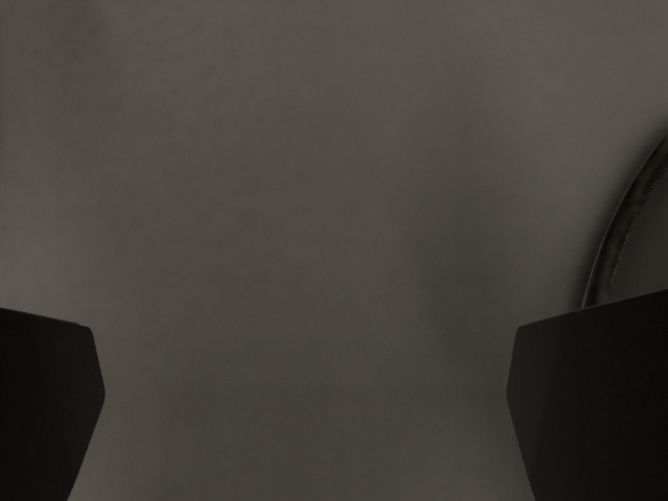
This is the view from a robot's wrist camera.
Is the spot at pixel (33, 396) less than 14 cm away from where the picture was taken?

yes

i need the depth for the spot at pixel (63, 466)

8.3 cm

Work out which of the spot at pixel (113, 429) and the spot at pixel (635, 464) is closer to the camera.

the spot at pixel (635, 464)

Quick one: depth of the spot at pixel (399, 224)?

18.9 cm

